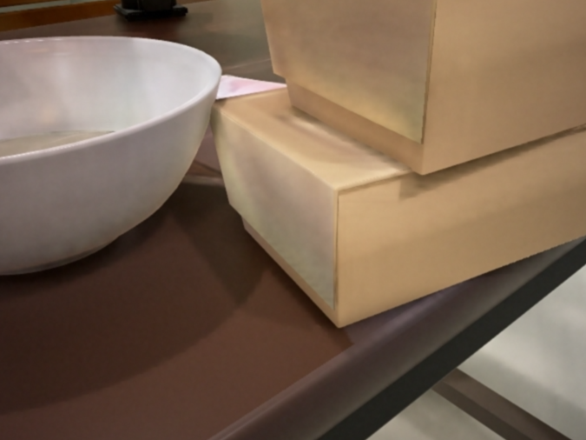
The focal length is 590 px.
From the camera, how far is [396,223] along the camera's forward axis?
0.156m

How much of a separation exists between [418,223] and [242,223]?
3.38 inches

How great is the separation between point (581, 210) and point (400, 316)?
0.256ft

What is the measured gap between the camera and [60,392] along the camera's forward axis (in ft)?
0.502

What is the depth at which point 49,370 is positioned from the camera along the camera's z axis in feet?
0.527

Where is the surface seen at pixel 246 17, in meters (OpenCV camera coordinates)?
(-0.047, -0.207, 0.609)

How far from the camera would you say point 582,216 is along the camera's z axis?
0.203 metres

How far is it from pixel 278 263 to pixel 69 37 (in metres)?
0.148

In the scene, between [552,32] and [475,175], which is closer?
[552,32]

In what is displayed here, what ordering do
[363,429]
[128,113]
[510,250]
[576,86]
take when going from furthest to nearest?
[128,113] → [363,429] → [510,250] → [576,86]

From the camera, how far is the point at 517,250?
19.5 centimetres

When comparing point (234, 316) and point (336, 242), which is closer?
point (336, 242)

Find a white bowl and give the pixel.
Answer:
(108,176)

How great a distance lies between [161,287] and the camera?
0.193 metres

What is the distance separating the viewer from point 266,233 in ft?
0.631

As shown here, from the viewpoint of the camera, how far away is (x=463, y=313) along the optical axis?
7.79 inches

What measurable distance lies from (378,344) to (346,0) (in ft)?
0.304

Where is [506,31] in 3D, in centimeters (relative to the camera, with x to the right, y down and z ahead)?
(4.8, -4.2, 13.2)
